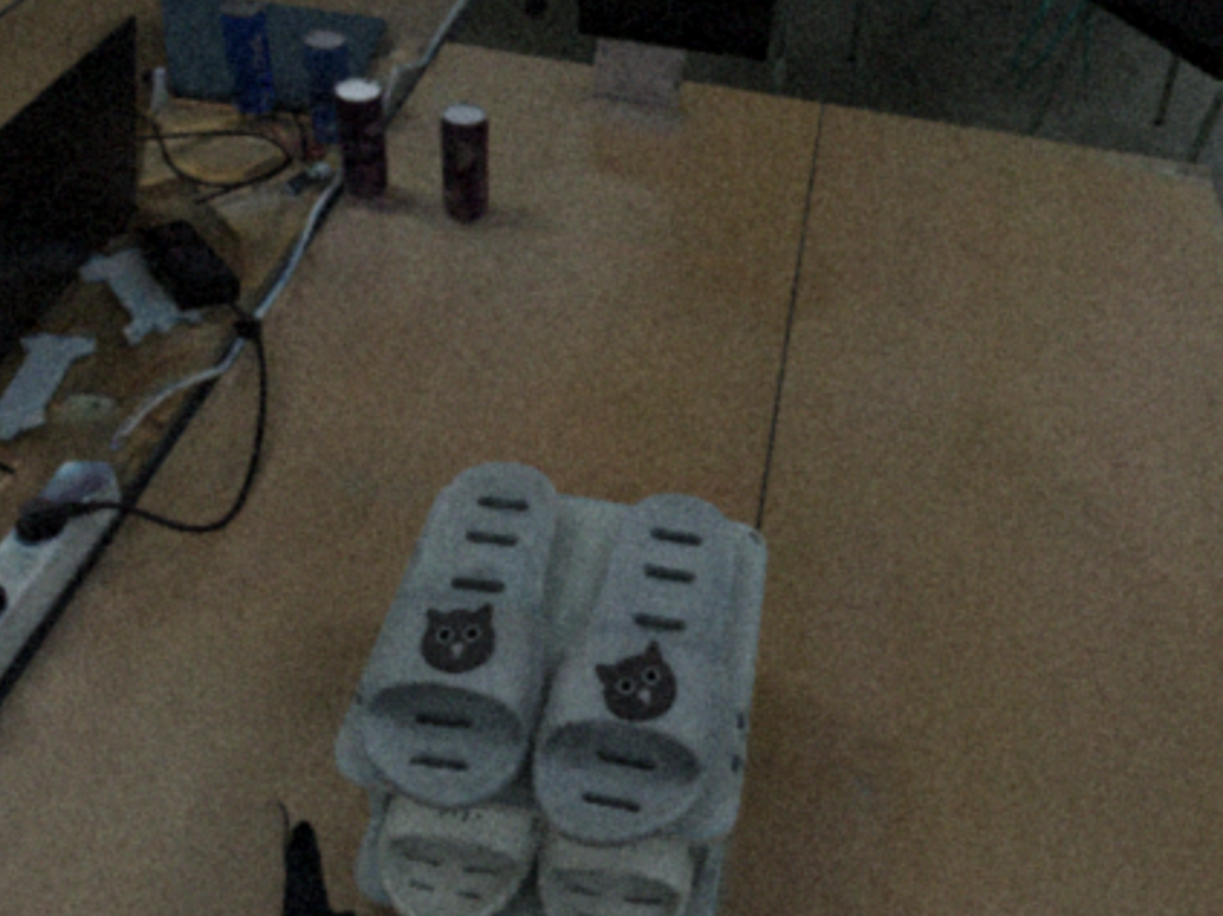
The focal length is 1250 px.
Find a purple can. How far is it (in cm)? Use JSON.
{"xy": [458, 171], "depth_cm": 140.6}
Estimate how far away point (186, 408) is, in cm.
117.8
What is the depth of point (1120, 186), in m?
1.661
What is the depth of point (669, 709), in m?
0.731
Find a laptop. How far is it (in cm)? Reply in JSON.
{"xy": [27, 215], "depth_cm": 116.6}
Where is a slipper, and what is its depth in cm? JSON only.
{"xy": [426, 677], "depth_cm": 73.4}
